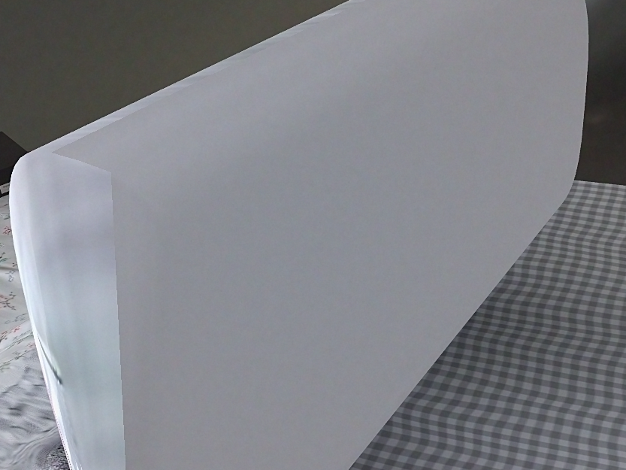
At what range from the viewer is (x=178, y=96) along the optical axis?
103.3 cm

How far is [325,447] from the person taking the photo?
1.048 m

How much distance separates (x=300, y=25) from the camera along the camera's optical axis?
1.219 metres

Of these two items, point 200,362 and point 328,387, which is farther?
point 328,387

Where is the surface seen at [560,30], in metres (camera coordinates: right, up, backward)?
(0.337, 0.279, -1.415)

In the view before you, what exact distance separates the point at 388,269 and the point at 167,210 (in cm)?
31.3

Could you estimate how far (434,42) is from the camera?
1204 millimetres

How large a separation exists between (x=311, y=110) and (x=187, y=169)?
6.95 inches

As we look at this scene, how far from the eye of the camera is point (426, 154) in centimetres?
116.0

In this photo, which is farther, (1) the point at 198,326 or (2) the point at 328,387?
(2) the point at 328,387

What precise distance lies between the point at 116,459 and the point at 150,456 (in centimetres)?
3.3

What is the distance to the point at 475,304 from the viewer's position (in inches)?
53.39

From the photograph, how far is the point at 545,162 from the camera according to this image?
1448 mm

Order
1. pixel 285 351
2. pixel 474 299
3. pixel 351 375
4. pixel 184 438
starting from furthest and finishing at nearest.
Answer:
pixel 474 299 → pixel 351 375 → pixel 285 351 → pixel 184 438

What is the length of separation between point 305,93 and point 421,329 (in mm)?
319

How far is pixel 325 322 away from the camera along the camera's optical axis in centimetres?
102.4

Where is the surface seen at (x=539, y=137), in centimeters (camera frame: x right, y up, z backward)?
(30.6, 13.1, -140.2)
